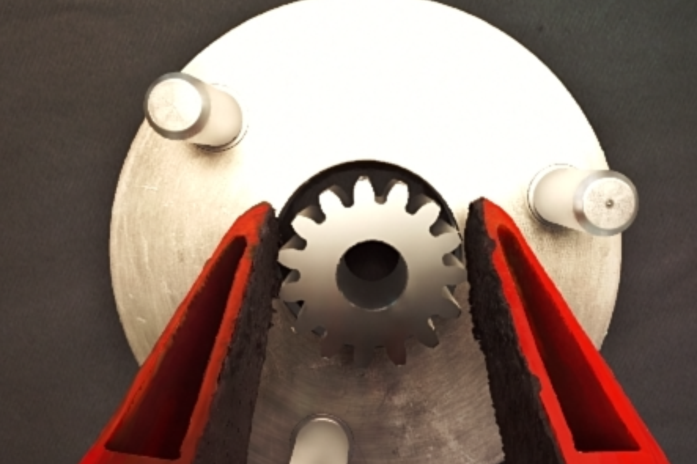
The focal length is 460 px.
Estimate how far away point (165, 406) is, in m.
0.075
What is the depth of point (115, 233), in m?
0.121
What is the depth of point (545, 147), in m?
0.121
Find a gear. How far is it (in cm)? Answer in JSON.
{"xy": [323, 298], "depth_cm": 10.0}
